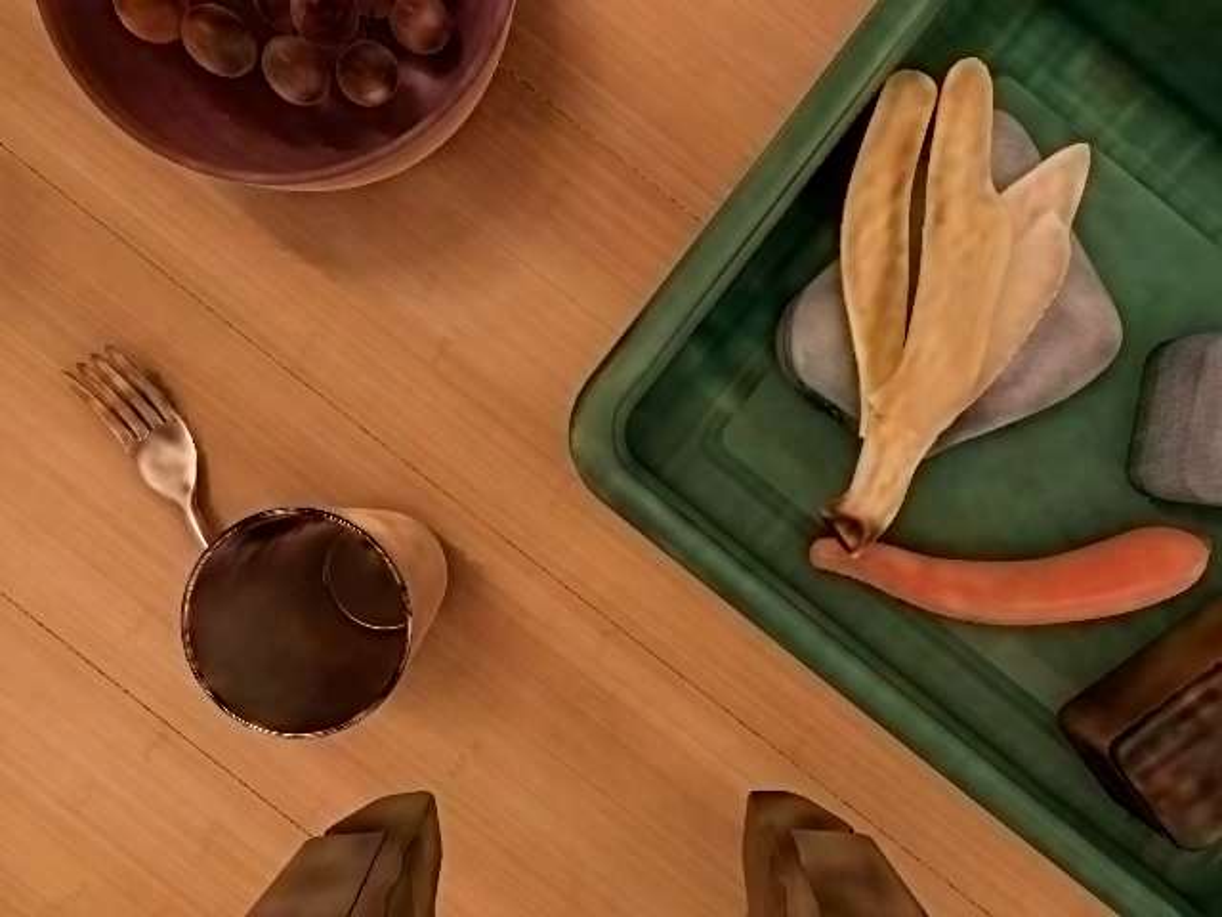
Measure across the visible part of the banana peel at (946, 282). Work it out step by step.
Real size: about 15.2 cm
Endpoints: (899, 509), (989, 76)
Size in the image = sqrt((989 - 899)^2 + (509 - 76)^2) = 442 px
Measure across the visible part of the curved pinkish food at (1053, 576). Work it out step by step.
Real size: about 11.6 cm
Endpoints: (869, 583), (1202, 572)
Size in the image = sqrt((1202 - 869)^2 + (583 - 572)^2) = 333 px
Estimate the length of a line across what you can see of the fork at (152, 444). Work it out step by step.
Real size: about 2.6 cm
Endpoints: (133, 460), (183, 420)
Size in the image = sqrt((183 - 133)^2 + (460 - 420)^2) = 64 px
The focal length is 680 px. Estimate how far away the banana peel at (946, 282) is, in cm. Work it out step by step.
Depth = focal length * real size / size in the image = 680 * 15.2 / 442 = 23.4 cm
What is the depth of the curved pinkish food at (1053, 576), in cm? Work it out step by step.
Depth = focal length * real size / size in the image = 680 * 11.6 / 333 = 23.7 cm
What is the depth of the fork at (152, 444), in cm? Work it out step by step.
Depth = focal length * real size / size in the image = 680 * 2.6 / 64 = 27.6 cm
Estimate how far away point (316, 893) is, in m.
0.081
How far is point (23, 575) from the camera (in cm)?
28.6
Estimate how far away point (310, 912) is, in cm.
7.9
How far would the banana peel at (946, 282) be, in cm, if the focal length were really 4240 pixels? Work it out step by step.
Depth = focal length * real size / size in the image = 4240 * 15.2 / 442 = 145.8 cm
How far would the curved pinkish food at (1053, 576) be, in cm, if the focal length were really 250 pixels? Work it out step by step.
Depth = focal length * real size / size in the image = 250 * 11.6 / 333 = 8.7 cm
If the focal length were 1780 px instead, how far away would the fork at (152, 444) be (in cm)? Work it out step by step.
Depth = focal length * real size / size in the image = 1780 * 2.6 / 64 = 72.3 cm
